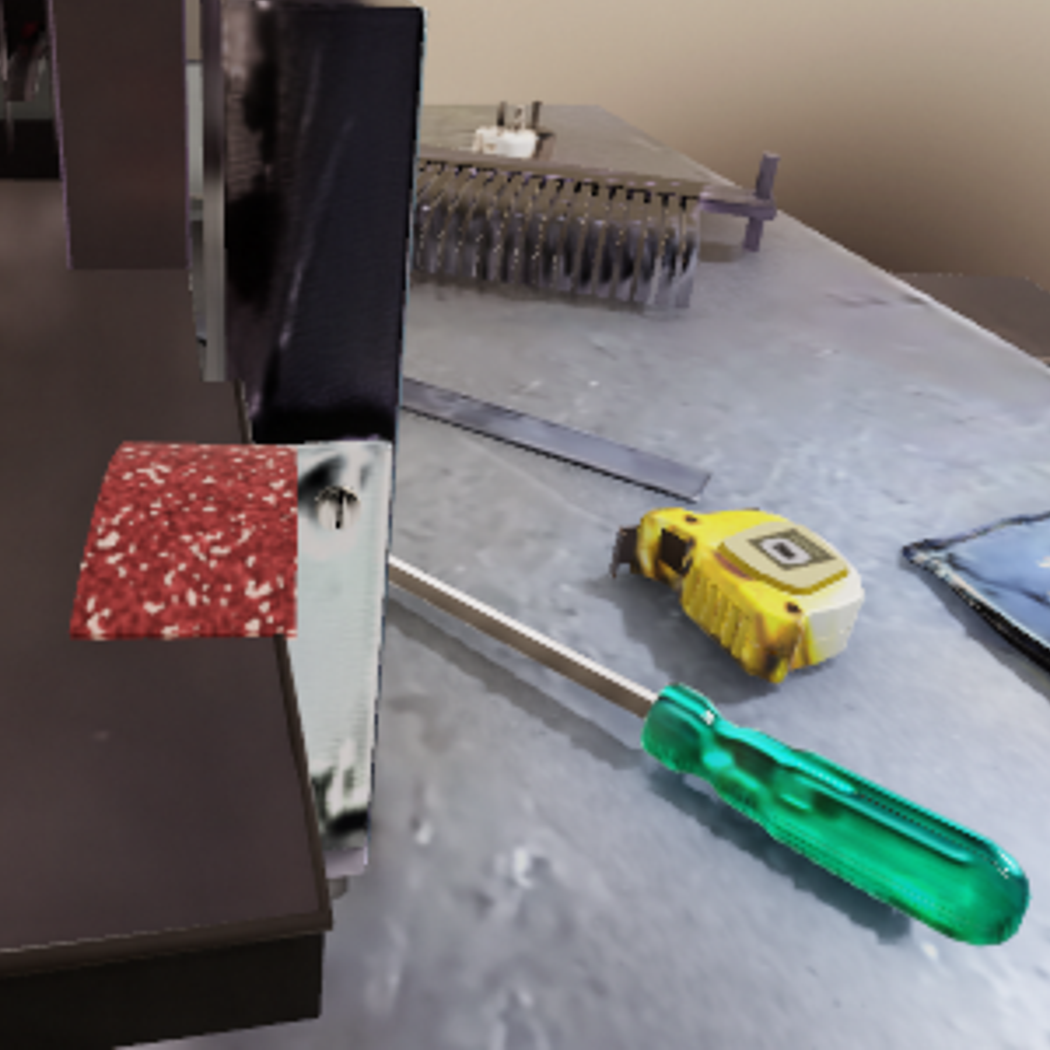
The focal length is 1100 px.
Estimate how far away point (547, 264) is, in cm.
59.3
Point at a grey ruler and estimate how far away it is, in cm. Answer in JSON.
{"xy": [684, 481], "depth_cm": 43.0}
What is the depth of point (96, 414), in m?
0.175
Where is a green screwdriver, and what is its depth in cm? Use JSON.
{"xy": [831, 803], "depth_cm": 26.5}
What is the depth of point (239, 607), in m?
0.130
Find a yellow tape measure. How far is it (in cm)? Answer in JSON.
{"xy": [775, 593], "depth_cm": 33.2}
